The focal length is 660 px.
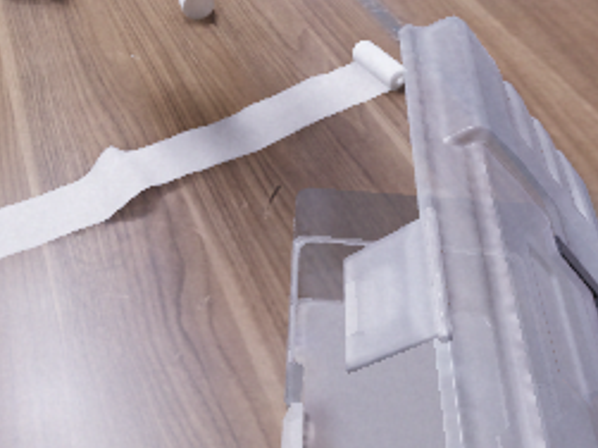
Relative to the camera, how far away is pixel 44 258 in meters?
0.430

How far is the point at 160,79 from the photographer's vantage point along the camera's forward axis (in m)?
0.593

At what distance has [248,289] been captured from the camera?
429 millimetres

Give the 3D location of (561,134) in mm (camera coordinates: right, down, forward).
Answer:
(201, -65, 580)

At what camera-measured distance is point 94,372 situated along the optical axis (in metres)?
0.369

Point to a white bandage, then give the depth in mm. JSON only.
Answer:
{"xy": [129, 168], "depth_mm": 477}

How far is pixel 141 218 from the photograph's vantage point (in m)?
0.467

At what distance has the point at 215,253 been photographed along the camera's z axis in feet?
1.472

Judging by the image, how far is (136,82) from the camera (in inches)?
23.15

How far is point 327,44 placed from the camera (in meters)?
0.655
